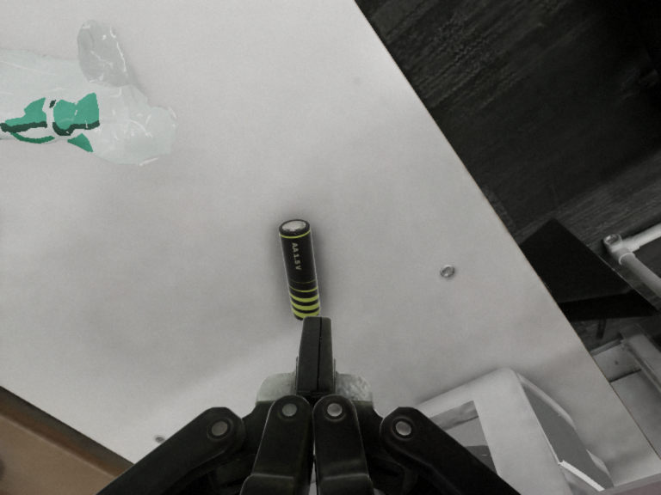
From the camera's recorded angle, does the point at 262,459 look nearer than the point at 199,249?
Yes

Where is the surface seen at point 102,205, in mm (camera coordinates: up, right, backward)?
(19, -104, -181)

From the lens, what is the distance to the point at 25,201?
0.181 meters

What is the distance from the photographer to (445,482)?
9.3 cm

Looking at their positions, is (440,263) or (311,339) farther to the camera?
(440,263)

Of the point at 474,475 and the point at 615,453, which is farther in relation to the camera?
the point at 615,453

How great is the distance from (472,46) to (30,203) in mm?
945

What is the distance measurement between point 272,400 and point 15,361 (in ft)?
0.678

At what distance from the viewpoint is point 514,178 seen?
1.038 meters

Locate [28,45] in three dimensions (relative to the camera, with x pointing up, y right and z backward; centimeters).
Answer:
(7.6, -11.3, -14.8)

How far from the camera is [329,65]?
0.149m

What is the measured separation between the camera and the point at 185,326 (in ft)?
0.710

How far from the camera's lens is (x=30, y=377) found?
0.794ft

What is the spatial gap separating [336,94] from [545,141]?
101.1 centimetres

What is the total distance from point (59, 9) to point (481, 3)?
0.930 m

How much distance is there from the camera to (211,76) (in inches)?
5.98

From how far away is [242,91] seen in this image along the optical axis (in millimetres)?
154
